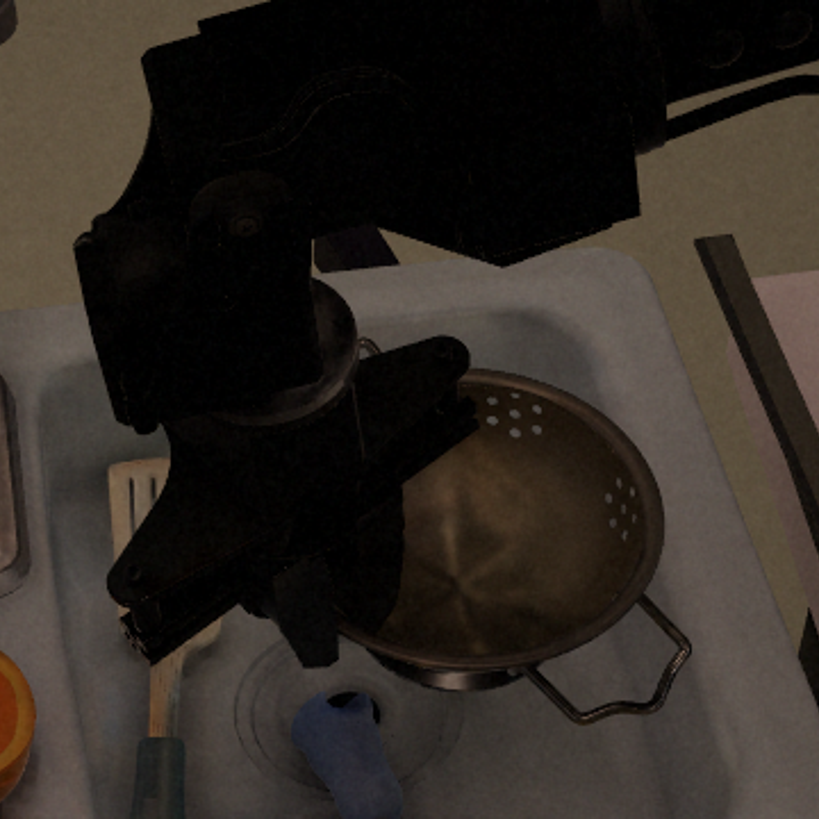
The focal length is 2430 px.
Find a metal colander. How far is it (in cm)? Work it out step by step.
Position in the image: (553, 588)
Endpoints: (479, 691), (622, 430)
Apparent size = √((622 - 479)² + (691 - 430)²) = 298 px
True size ≈ 7.7 cm
Depth = focal length · true size / apparent size = 2430 · 7.7 / 298 = 62.8 cm
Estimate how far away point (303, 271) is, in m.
0.471
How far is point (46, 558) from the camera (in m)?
0.700
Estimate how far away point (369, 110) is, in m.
0.445
